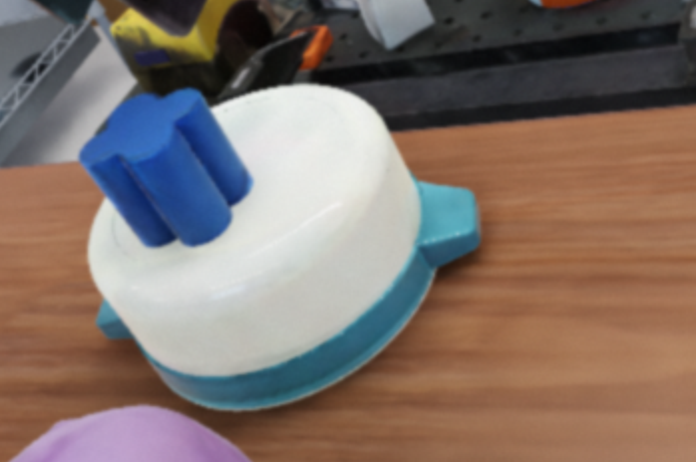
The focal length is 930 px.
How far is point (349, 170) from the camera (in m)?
0.323
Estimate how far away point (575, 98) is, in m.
0.498
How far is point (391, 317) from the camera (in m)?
0.334
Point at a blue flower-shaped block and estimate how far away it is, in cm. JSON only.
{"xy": [184, 174], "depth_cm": 29.9}
